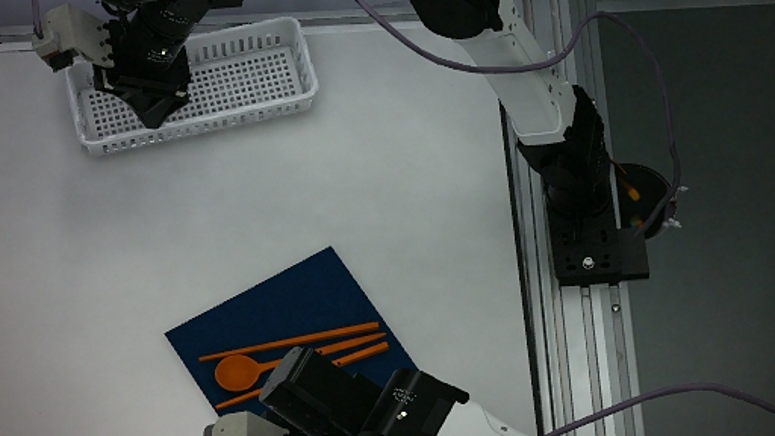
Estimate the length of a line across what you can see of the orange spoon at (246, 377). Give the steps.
Real size: about 3.4 cm
Endpoints: (245, 389), (249, 357)
Apparent size = sqrt((249 - 245)^2 + (389 - 357)^2) = 32 px
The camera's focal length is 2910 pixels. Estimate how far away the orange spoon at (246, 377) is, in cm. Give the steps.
Depth = focal length * real size / apparent size = 2910 * 3.4 / 32 = 309.2 cm
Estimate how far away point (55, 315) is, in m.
3.011
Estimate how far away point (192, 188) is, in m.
3.092
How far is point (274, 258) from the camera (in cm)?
304.5
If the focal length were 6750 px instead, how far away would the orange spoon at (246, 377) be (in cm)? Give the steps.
Depth = focal length * real size / apparent size = 6750 * 3.4 / 32 = 717.2 cm
